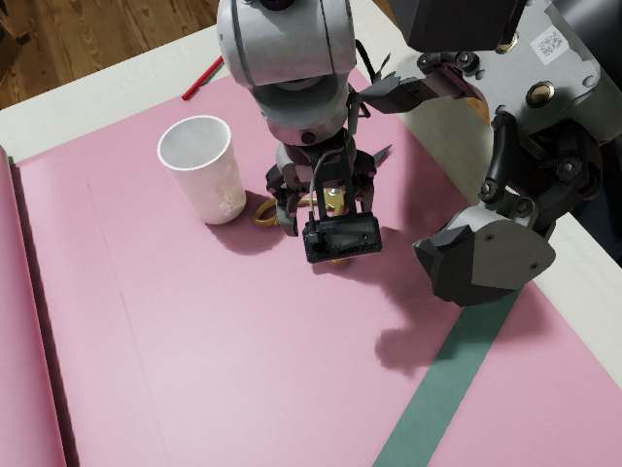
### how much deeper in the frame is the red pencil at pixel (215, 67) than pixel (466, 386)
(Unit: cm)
34.6

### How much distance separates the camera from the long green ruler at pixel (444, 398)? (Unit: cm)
59.4

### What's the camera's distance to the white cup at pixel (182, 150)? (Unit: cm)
74.1

